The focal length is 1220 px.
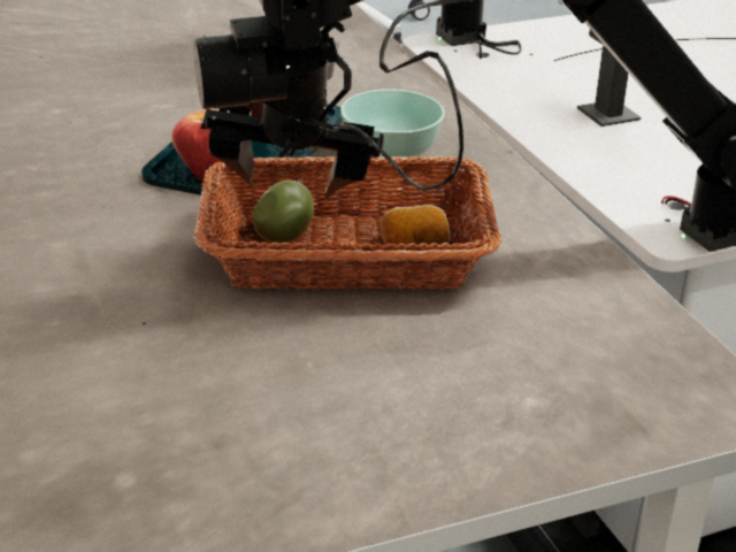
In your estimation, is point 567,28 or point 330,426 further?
point 567,28

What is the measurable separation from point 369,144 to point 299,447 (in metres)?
0.310

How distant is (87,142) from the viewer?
58.04 inches

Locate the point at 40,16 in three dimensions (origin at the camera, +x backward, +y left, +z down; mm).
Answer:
(-1826, 490, -388)

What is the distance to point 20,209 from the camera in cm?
133.0

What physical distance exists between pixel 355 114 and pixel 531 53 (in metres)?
0.378

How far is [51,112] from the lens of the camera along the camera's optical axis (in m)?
1.543

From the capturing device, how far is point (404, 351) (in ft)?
3.689

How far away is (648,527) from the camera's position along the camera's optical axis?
1160mm

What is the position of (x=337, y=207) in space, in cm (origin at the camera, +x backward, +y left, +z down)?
(-131.6, 3.3, -7.4)

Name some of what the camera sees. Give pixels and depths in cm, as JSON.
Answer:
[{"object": "green fruit", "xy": [274, 209], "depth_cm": 123.8}]

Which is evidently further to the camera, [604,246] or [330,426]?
[604,246]

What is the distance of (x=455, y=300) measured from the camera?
1.199 metres

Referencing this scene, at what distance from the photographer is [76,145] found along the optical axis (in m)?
1.465

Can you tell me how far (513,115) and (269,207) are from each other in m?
0.437

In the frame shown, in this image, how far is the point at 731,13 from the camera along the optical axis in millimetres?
1889

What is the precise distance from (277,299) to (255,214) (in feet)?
0.356

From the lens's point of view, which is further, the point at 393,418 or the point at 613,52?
the point at 613,52
